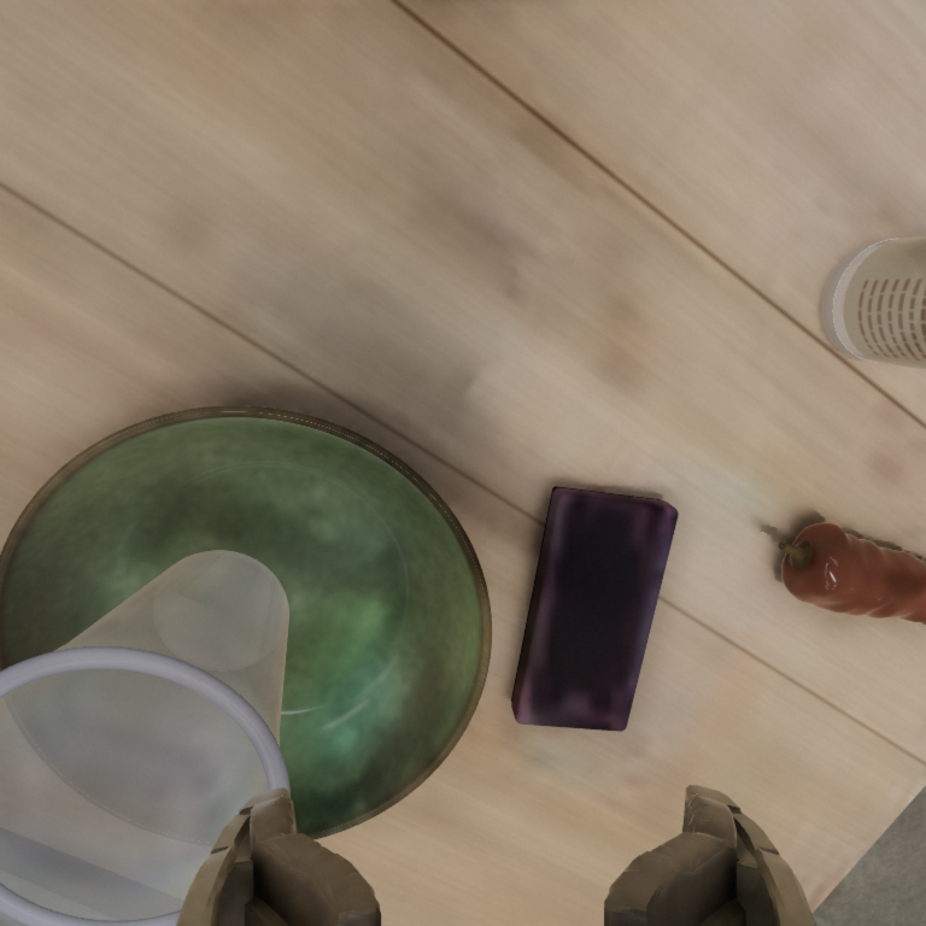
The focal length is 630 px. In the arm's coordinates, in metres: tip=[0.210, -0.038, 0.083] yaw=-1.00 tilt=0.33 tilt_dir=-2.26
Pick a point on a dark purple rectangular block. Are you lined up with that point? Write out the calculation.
Dark purple rectangular block: at (602, 588)
Where the gripper would land: (451, 617)
Gap right in the picture: about 0.077 m
Gap up in the picture: about 0.005 m
Picture right, in the arm's axes = (cos(yaw), sin(yaw)) = (cos(-1.00), sin(-1.00)) = (0.540, -0.841)
Picture up, in the arm's axes = (-sin(yaw), cos(yaw)) = (0.841, 0.540)
Move = gap right * picture right + gap up * picture up = 0.077 * (0.540, -0.841) + 0.005 * (0.841, 0.540) = (0.046, -0.062) m
Target = tip + move = (0.210, -0.038) + (0.046, -0.062) = (0.256, -0.100) m
Distance to move = sqrt(0.046^2 + (-0.062)^2) = 0.077 m
Lined up (within 0.02 m)? 0.077 >= 0.02, so no
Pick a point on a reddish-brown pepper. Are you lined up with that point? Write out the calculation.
Reddish-brown pepper: at (866, 582)
Where the gripper would land: (451, 617)
Gap right in the picture: about 0.209 m
Gap up in the picture: about 0.009 m
Picture right, in the arm's axes = (cos(yaw), sin(yaw)) = (cos(-1.00), sin(-1.00)) = (0.540, -0.841)
Picture up, in the arm's axes = (-sin(yaw), cos(yaw)) = (0.841, 0.540)
Move = gap right * picture right + gap up * picture up = 0.209 * (0.540, -0.841) + 0.009 * (0.841, 0.540) = (0.120, -0.171) m
Target = tip + move = (0.210, -0.038) + (0.120, -0.171) = (0.330, -0.209) m
Distance to move = sqrt(0.120^2 + (-0.171)^2) = 0.209 m
Lined up (within 0.02 m)? 0.209 >= 0.02, so no
